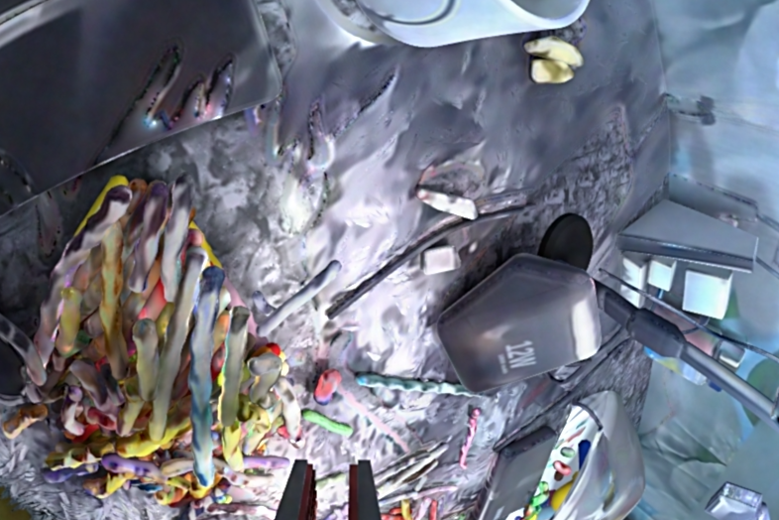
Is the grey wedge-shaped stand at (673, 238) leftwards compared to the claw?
no
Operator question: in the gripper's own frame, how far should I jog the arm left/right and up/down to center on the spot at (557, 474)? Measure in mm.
You'd move 230 millimeters to the right and 182 millimeters down.
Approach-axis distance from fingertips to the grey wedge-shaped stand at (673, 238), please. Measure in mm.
172 millimeters along the approach axis.
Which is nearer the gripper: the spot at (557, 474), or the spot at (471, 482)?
The spot at (471, 482), it's closer.
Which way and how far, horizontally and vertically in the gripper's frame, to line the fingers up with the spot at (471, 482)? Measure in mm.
The in-plane displacement from the gripper axis to the spot at (471, 482) amounts to 119 millimeters to the right and 160 millimeters down.
